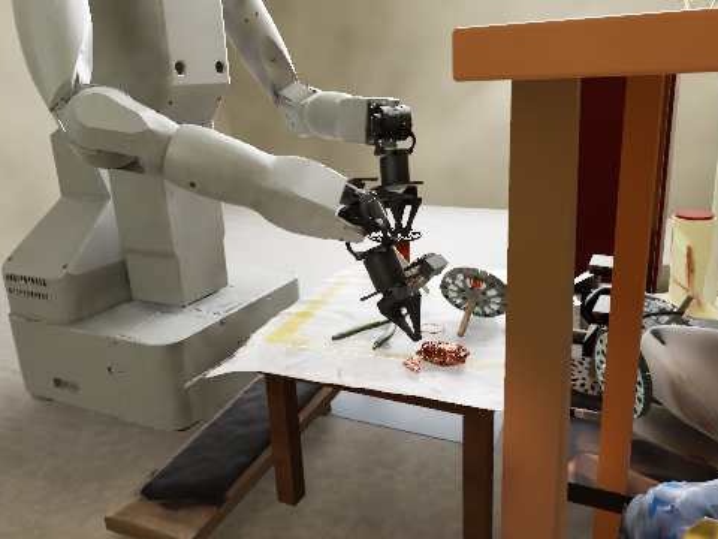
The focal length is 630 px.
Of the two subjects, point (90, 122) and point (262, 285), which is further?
point (262, 285)

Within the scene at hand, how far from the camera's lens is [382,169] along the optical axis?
1216mm

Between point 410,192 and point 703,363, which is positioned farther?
point 410,192

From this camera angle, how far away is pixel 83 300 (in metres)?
1.358

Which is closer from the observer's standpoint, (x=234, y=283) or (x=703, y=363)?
(x=703, y=363)

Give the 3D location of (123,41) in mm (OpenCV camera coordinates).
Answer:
(-459, -445, 1239)

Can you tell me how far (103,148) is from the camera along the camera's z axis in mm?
963

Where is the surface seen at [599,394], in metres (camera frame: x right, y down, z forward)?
(0.389, 0.202, 1.017)

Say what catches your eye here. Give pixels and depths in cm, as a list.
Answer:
- grey stator [462,286]: 108.2 cm

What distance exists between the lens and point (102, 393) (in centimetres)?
133.4

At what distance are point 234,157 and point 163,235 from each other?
437mm

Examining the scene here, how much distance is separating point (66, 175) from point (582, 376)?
122.1 centimetres

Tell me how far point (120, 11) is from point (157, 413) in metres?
0.788

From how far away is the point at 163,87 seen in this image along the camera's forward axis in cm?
122.6

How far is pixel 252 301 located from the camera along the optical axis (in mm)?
1432

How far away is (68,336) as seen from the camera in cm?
133.3

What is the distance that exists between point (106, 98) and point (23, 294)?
62.9 cm

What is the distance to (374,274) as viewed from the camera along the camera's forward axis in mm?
1010
